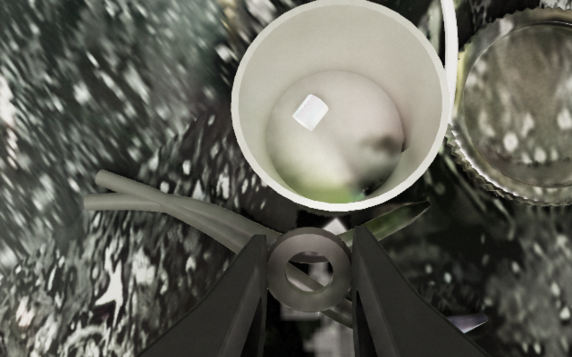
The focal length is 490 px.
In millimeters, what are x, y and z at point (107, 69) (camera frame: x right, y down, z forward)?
(-73, -45, 200)

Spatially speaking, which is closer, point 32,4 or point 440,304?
point 440,304

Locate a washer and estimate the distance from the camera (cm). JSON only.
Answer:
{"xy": [311, 235], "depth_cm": 11.7}

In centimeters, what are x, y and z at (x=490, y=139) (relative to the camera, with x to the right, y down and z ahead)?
(7.7, -1.5, 18.3)

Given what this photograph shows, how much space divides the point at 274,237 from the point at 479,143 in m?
0.084

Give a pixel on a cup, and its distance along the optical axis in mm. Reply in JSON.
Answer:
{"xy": [327, 58], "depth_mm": 177}

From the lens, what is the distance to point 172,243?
0.629 feet

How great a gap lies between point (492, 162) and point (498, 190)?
0.011 meters

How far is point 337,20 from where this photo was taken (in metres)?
0.146

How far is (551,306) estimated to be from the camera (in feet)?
0.586

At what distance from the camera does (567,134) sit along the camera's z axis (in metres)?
0.181

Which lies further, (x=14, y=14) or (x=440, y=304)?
(x=14, y=14)

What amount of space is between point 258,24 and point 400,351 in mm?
160

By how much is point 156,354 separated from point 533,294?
0.156 m

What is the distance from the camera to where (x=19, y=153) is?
0.656 feet

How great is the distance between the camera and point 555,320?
7.02 inches

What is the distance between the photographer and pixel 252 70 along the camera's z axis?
14.4cm

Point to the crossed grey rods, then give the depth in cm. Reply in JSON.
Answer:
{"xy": [127, 195], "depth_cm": 18.9}

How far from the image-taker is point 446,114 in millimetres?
132
